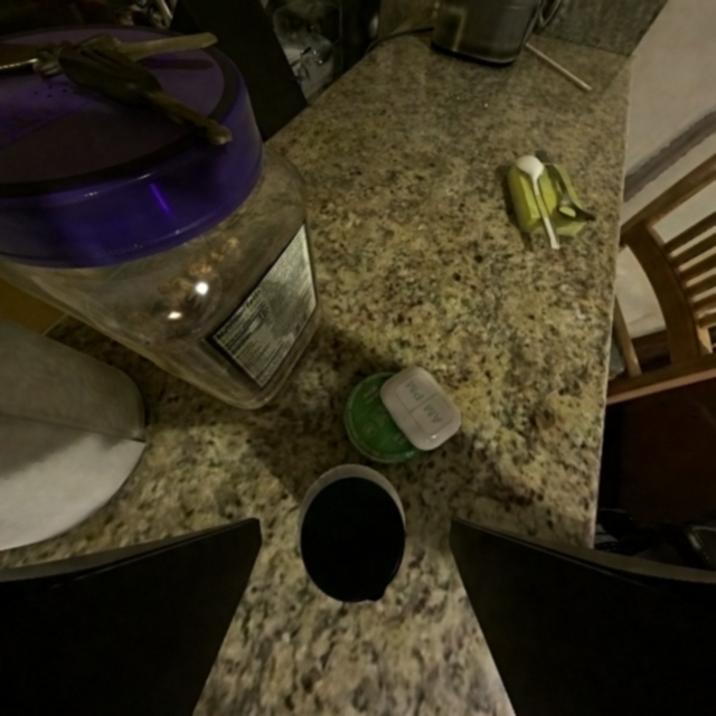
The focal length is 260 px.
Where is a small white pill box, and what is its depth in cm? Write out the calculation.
Position in the image: (421, 413)
Opposite edges: (395, 375), (446, 440)
Apparent size = √((446 - 395)² + (440 - 375)²) = 83 px
Real size ≈ 5.8 cm
Distance = focal length × real size / apparent size = 260 × 5.8 / 83 = 18.2 cm
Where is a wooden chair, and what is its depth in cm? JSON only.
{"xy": [687, 327], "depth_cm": 58.0}
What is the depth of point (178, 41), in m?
0.088
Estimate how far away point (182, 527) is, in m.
0.182
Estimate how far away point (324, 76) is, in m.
0.600
